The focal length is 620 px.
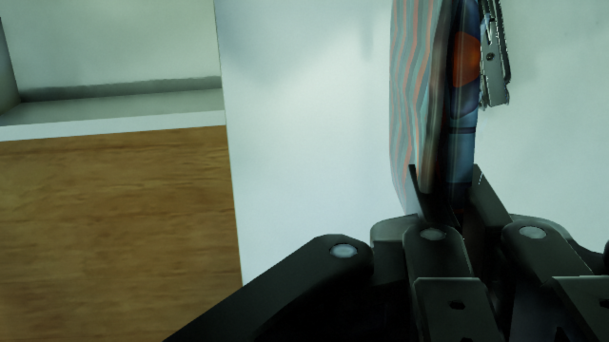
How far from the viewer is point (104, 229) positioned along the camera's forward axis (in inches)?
47.71

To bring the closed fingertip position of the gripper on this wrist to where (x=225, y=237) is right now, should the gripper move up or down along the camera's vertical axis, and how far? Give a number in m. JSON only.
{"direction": "down", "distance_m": 0.123}

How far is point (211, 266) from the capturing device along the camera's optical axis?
124.1cm

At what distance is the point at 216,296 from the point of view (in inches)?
49.86

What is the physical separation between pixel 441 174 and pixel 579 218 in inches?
10.90

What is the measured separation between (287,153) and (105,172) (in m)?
0.87

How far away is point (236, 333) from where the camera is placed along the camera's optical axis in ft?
0.32

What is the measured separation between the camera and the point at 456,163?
148mm

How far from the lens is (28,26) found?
49.0 cm

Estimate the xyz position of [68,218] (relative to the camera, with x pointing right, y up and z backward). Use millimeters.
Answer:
(-460, -94, -1204)

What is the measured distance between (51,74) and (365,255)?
0.45 meters

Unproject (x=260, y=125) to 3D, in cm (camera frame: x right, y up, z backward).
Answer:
(-2.7, 2.7, -37.1)

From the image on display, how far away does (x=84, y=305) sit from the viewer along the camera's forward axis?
1274 mm

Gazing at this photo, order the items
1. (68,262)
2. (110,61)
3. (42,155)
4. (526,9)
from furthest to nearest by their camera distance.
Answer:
(68,262) → (42,155) → (110,61) → (526,9)

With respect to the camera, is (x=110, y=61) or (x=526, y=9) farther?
(x=110, y=61)

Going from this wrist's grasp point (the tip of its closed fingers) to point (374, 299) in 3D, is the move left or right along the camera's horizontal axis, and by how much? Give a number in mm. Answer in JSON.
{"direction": "left", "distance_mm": 24}

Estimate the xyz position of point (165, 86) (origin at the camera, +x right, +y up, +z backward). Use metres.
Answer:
(-0.115, 0.069, -0.509)

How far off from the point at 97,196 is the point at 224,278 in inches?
11.72

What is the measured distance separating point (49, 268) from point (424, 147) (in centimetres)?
124.1

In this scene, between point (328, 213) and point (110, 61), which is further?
point (110, 61)

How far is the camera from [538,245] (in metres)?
0.12

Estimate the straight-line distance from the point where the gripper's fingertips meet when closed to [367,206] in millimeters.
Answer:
221

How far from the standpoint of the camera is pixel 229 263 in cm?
123.9

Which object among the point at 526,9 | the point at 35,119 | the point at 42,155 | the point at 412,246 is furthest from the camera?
the point at 42,155

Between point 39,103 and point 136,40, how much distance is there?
0.10 m

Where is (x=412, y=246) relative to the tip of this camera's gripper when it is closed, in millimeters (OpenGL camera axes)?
(-17, -7, 50)
